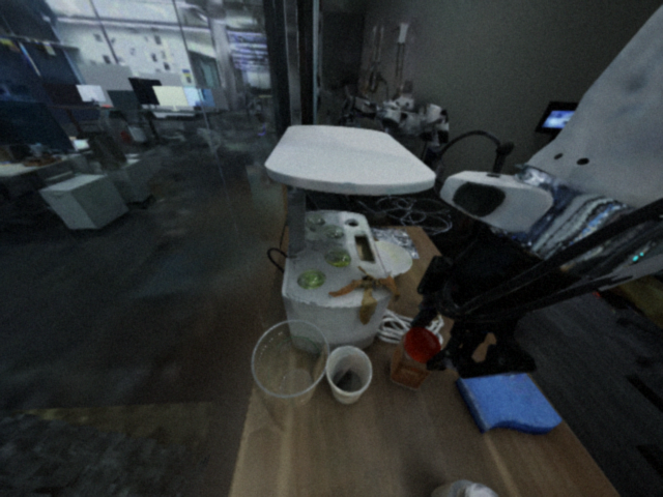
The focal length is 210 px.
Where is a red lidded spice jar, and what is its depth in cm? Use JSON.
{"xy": [400, 360], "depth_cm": 29.0}
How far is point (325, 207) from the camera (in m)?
1.041
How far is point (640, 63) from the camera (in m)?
0.109
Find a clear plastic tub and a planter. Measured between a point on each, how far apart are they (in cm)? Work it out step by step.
Clear plastic tub: at (285, 350), depth ≈ 31.3 cm
Planter: at (312, 249), depth ≈ 36.3 cm
Gap across the image ≈ 15.5 cm
Depth gap = 36.3 − 31.3 = 5.0 cm
Straight-line distance = √(gap across the image² + depth gap²) = √(15.5² + 5.0²) = 16.3 cm
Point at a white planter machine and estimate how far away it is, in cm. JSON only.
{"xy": [341, 146], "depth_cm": 25.5}
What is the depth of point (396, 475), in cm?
25.1
